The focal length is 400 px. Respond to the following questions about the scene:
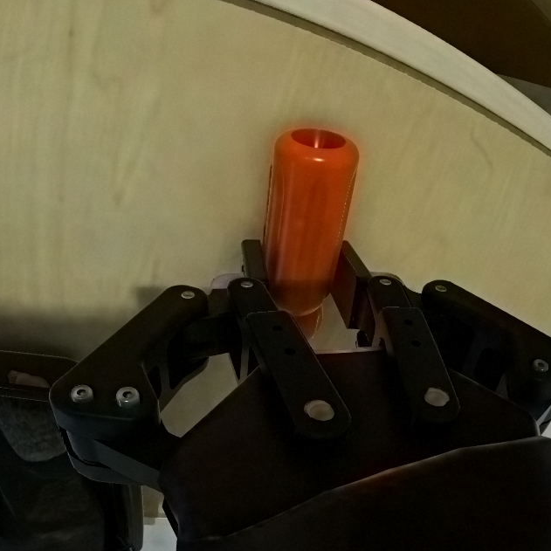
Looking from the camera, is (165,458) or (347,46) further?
(347,46)

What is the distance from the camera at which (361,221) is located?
0.184m

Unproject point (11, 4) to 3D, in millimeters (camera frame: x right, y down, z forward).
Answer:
(-88, -88, 91)

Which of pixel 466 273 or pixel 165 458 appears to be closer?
pixel 165 458

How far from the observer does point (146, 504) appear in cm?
28.0

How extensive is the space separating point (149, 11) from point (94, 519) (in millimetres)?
261

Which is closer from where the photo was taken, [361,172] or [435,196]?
[361,172]

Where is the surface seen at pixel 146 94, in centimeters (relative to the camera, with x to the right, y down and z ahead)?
(-4.5, -6.3, 12.5)

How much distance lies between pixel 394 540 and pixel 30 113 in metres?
0.152

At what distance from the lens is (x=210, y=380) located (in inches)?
8.35

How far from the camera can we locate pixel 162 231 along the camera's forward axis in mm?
156

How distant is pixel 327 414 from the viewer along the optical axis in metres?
0.072

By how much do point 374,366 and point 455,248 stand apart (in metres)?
0.149

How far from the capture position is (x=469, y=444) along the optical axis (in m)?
0.072

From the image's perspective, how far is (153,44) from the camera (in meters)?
0.116

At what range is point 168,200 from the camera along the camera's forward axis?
0.150 meters

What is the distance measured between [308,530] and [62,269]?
0.488ft
